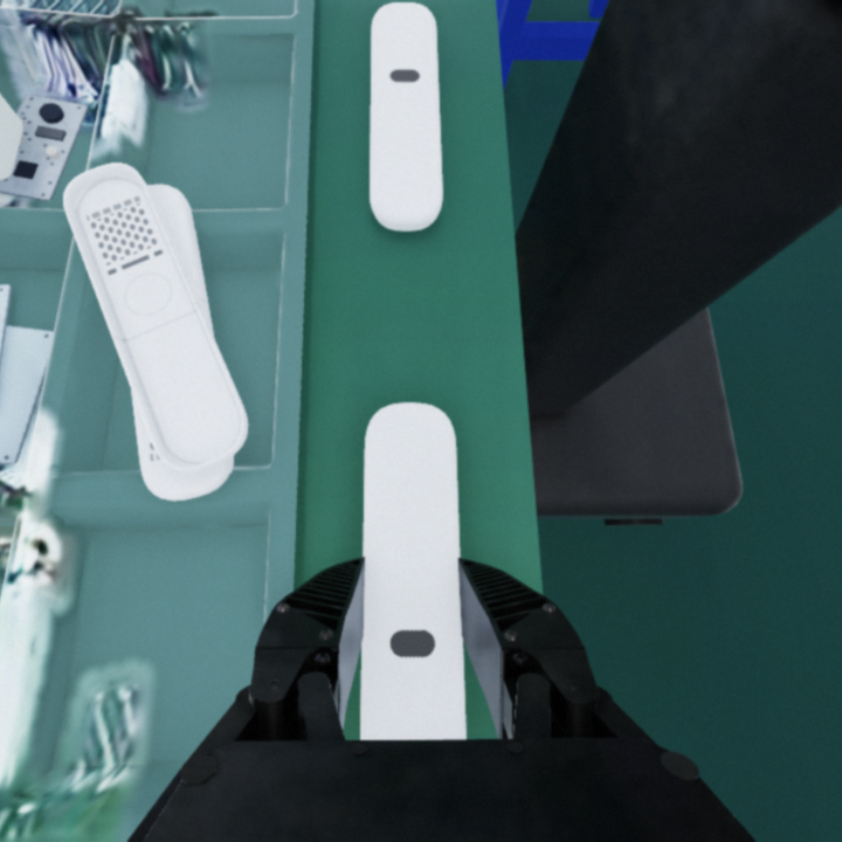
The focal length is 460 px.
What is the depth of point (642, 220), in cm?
28.5
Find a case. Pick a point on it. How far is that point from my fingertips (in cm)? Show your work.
Where the fingertips would meet: at (411, 589), depth ≈ 18.3 cm
Case: at (183, 395), depth ≈ 18.7 cm
Forward = object depth − fingertip depth = 18.7 − 18.3 = 0.4 cm
Right of the fingertips ≈ -9.3 cm
Down from the fingertips ≈ -7.7 cm
Distance = √(forward² + right² + down²) = √(0.4² + (-9.3)² + (-7.7)²) = 12.1 cm
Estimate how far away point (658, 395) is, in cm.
72.3
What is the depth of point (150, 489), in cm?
18.1
